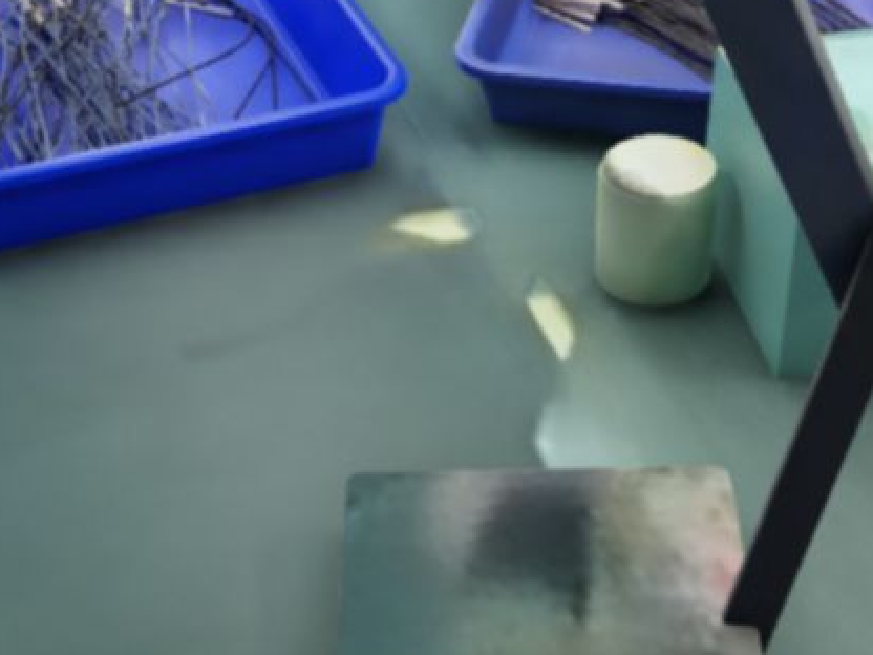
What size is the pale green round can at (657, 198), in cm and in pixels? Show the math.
True size ≈ 8.1 cm
Opposite edges: (653, 306), (660, 134)
Size in the image = √((660 − 653)² + (306 − 134)²) = 172 px
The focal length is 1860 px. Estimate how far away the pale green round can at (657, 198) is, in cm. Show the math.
Distance = focal length × true size ÷ size in the image = 1860 × 8.1 ÷ 172 = 87.6 cm
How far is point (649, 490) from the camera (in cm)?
74.1
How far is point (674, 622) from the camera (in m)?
0.685
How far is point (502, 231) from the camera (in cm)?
94.0
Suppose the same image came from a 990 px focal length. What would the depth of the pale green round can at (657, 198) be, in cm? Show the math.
Distance = focal length × true size ÷ size in the image = 990 × 8.1 ÷ 172 = 46.6 cm
